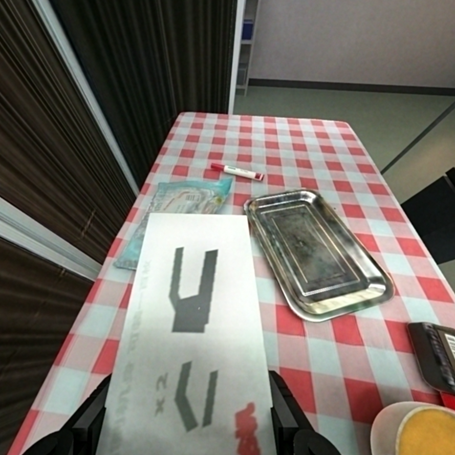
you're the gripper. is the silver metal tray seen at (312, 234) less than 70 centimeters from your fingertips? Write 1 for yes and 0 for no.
1

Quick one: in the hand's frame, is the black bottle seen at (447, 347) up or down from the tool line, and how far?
4.7 centimeters down

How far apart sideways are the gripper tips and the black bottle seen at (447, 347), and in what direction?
30.6 centimeters to the right

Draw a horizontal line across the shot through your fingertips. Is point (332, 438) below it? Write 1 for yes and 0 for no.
1

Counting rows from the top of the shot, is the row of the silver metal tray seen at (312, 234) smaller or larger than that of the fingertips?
Smaller

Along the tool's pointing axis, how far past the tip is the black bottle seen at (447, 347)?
About 11.3 centimeters

